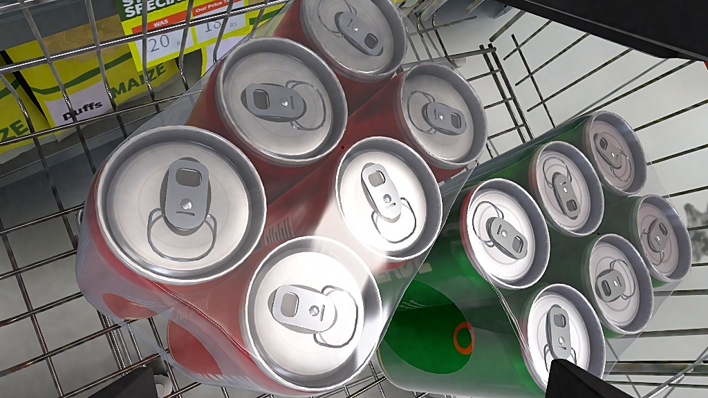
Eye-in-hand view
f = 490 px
The alignment correction needed for the spot at (683, 18) in the gripper's frame is 7.4cm right and 7.8cm up.
The lateral shift required before the jaws line up with the spot at (453, 311) is 5.7cm right.
To reach the spot at (416, 316), the hand has to go right.
